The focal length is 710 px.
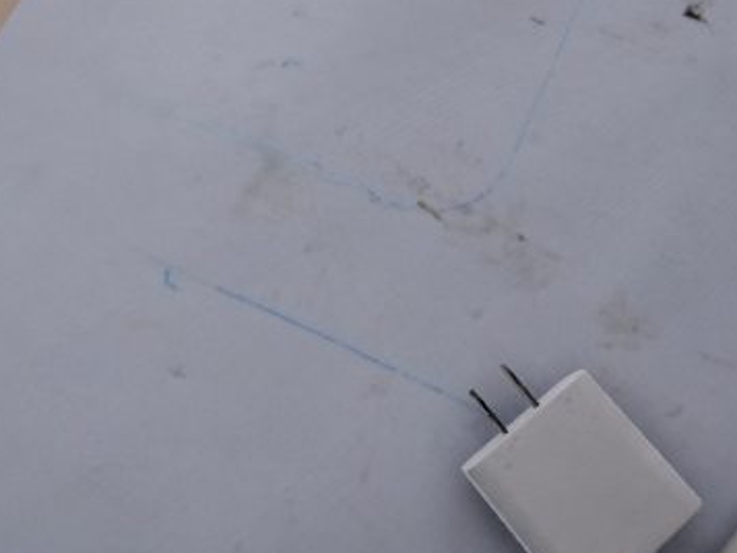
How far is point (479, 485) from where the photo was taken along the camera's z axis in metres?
0.21

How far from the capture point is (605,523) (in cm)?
20.2

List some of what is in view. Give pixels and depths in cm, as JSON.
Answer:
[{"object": "white usb wall charger", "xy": [603, 471], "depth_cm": 20.5}]

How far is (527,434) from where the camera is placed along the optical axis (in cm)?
20.7

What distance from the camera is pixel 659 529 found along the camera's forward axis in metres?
0.20

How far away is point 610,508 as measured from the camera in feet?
0.66

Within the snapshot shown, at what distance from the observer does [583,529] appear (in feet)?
0.66

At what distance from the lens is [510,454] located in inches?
8.13
